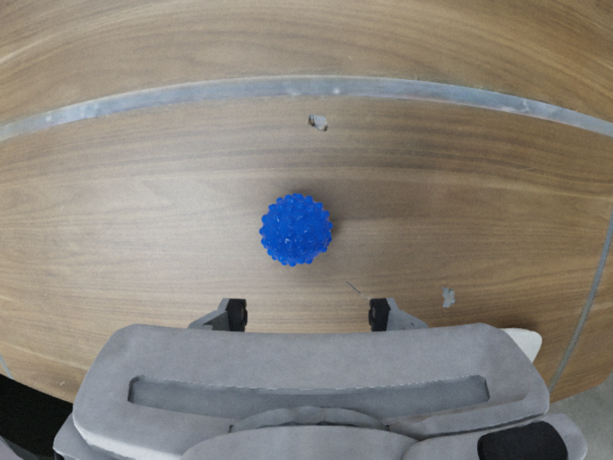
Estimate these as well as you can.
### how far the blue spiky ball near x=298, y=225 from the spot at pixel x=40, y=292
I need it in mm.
389

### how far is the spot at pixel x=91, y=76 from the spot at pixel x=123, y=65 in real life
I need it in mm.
42

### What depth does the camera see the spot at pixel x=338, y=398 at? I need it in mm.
106

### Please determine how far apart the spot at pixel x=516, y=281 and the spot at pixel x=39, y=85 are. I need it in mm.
607

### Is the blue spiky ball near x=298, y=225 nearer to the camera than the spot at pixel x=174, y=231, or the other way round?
blue spiky ball near x=298, y=225

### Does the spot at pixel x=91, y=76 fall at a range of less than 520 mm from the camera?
Yes

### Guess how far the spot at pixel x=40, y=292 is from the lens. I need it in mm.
326

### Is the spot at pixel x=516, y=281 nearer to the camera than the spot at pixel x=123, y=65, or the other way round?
spot at pixel x=123, y=65

